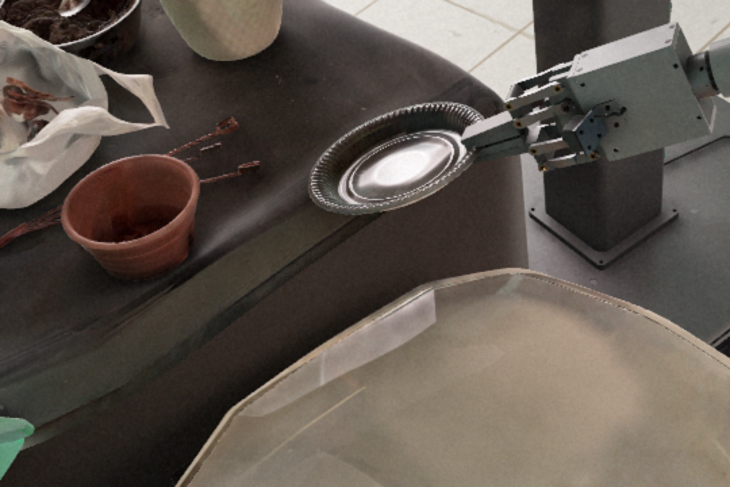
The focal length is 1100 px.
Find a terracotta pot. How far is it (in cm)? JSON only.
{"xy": [103, 211], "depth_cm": 108.4}
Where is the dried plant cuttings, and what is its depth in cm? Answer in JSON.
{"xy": [34, 104], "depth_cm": 114.5}
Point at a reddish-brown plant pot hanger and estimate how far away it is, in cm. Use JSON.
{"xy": [20, 227], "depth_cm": 110.7}
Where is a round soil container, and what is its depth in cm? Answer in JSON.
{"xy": [115, 50], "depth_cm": 130.4}
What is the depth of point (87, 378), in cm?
96.1
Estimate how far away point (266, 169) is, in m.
1.148
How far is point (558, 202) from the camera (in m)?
1.727
